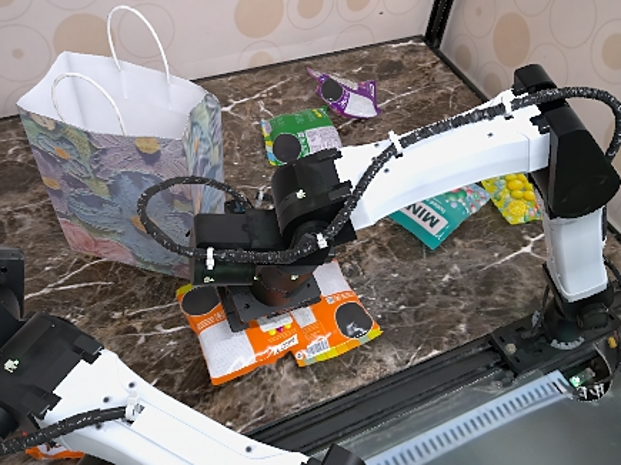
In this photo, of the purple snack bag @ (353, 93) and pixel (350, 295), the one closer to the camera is pixel (350, 295).
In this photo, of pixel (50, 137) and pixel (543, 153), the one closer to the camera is pixel (543, 153).
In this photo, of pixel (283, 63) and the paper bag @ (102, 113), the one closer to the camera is the paper bag @ (102, 113).
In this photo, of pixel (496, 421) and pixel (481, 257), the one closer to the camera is pixel (496, 421).
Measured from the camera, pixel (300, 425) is 29.8 in away.
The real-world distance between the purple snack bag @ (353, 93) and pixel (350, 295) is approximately 18.3 in.
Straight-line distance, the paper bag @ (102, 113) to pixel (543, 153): 23.2 in.
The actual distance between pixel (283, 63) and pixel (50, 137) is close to 25.5 in.
